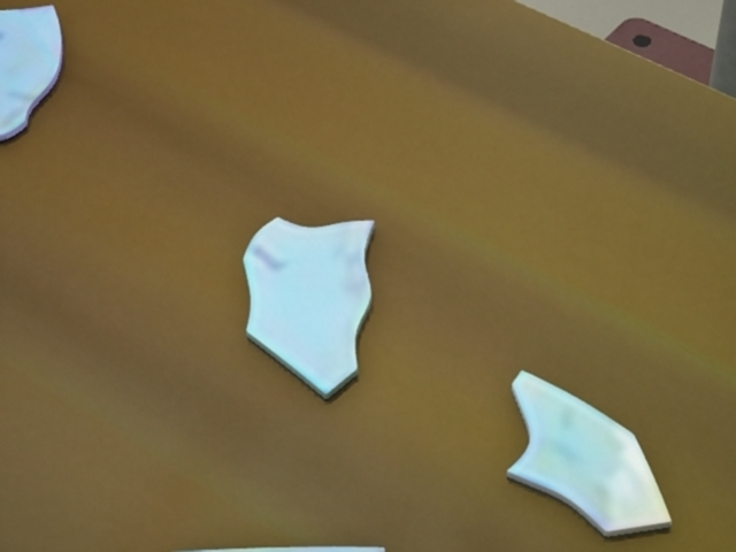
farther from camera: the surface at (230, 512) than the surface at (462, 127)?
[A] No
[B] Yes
A

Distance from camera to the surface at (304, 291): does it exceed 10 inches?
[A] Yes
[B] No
A

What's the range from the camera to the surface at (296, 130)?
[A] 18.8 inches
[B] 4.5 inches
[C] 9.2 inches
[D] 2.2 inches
A

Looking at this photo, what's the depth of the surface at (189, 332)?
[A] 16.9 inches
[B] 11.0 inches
A

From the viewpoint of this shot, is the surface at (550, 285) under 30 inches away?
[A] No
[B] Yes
B

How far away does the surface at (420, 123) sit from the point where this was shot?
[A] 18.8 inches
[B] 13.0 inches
A

